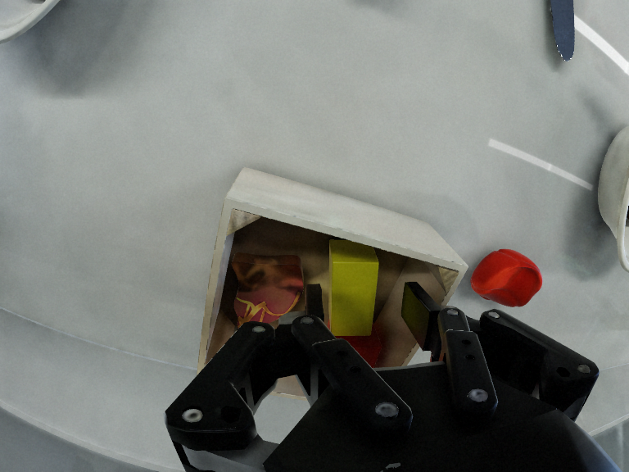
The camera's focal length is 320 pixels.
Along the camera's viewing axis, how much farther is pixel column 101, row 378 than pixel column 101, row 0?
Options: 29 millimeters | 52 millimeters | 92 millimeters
92 millimeters

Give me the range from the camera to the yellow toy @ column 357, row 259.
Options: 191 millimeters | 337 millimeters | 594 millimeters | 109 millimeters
191 millimeters

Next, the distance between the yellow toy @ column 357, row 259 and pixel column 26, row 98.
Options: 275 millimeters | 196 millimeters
275 millimeters

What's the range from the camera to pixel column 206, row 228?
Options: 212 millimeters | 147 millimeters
212 millimeters

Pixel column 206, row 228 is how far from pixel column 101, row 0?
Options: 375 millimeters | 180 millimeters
180 millimeters

